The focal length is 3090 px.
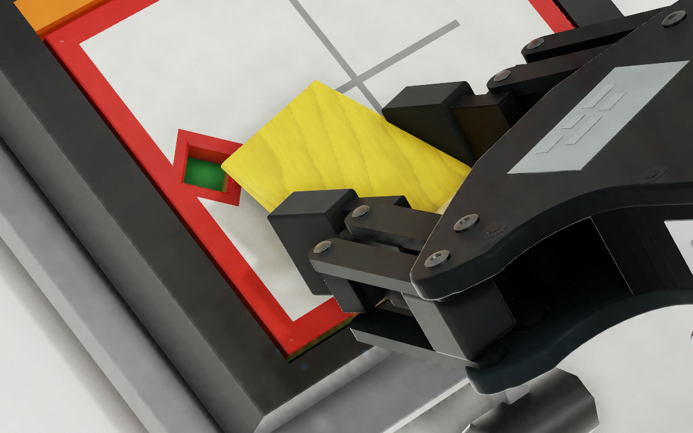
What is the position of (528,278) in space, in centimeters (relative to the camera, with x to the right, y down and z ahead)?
(3.0, 1.0, 51.5)

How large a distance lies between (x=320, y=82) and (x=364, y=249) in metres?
0.070

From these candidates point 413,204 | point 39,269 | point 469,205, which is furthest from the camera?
point 39,269

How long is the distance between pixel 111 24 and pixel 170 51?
0.042ft

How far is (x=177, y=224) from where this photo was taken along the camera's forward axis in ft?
1.946

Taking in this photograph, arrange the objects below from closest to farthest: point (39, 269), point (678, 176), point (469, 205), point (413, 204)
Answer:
1. point (678, 176)
2. point (469, 205)
3. point (413, 204)
4. point (39, 269)

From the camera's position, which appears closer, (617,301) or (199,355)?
(617,301)

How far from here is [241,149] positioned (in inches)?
22.69

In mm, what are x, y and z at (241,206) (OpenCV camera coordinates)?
(-20, -2, 599)

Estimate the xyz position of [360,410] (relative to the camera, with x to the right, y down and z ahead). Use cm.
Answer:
(0.3, 3.8, 61.1)

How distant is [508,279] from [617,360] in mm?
149

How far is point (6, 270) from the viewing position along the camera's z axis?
0.630 metres

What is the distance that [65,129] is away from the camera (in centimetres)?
59.5

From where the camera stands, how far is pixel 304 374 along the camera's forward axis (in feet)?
1.924

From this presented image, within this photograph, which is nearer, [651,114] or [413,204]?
[651,114]

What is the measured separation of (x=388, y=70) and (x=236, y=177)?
6.2cm

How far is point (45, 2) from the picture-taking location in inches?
23.89

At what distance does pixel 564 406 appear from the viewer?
2.058 ft

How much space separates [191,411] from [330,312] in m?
0.034

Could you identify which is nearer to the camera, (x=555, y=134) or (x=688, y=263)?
(x=688, y=263)

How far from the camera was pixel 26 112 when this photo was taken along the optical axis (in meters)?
0.597

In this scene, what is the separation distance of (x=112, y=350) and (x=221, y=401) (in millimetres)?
26

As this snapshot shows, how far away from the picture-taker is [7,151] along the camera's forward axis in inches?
24.22
